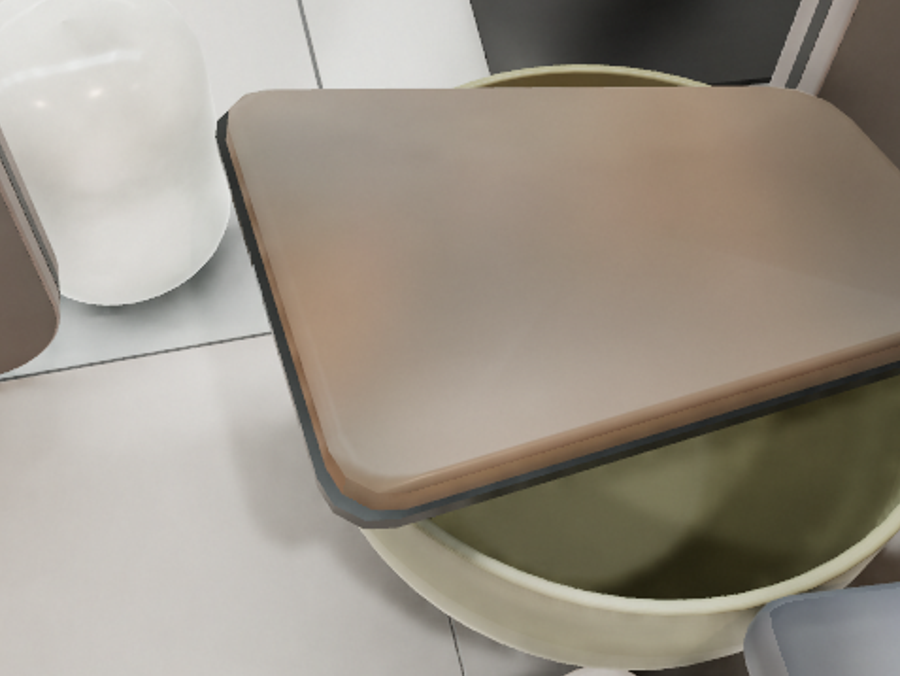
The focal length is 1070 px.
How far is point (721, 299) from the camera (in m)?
0.215
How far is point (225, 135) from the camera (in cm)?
25.6
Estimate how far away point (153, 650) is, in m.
0.285
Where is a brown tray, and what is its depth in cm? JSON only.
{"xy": [389, 289], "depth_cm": 21.8}
